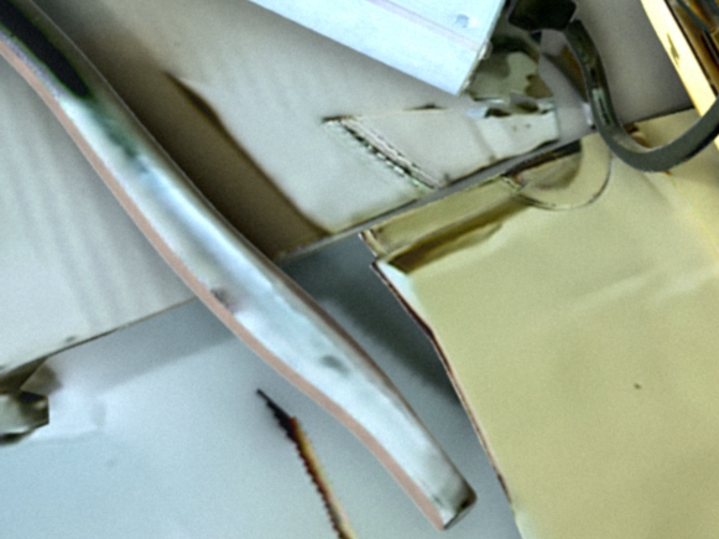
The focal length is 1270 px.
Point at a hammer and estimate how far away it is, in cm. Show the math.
Location: (149, 177)
Edge pixels: (188, 285), (241, 235)
Size in pixels = √((241 − 188)² + (285 − 235)²) = 73 px
True size ≈ 1.9 cm
Depth = focal length × true size / size in pixels = 1270 × 1.9 / 73 = 33.1 cm
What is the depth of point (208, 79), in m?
0.385
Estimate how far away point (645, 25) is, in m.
0.425
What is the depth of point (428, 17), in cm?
36.4
